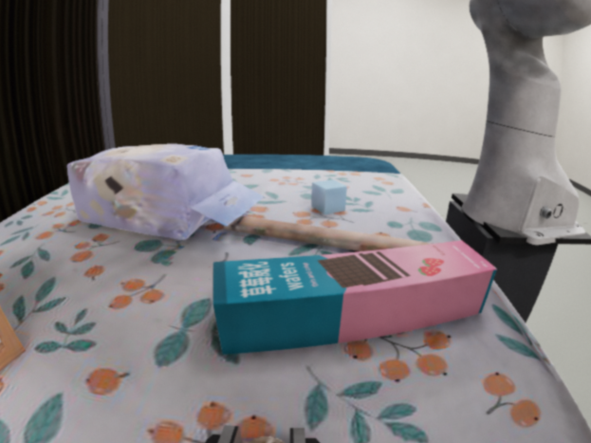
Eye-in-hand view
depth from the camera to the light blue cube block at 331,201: 42.0 centimetres.
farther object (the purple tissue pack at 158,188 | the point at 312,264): The purple tissue pack at 158,188.
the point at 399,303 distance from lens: 20.4 centimetres.
